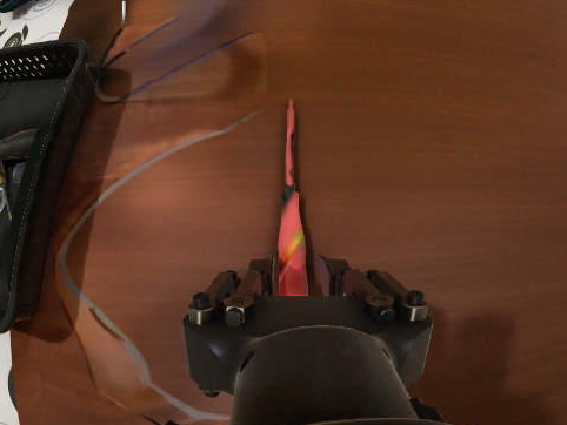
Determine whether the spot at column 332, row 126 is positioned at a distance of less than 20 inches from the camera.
Yes.
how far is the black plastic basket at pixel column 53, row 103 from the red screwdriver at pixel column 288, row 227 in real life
Approximately 20.5 centimetres.
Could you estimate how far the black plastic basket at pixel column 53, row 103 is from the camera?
Approximately 21.6 centimetres.
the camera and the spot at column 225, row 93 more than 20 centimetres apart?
Yes.
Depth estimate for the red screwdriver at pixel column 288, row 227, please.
Approximately 23.3 centimetres.
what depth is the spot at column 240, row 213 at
Approximately 25.2 centimetres.
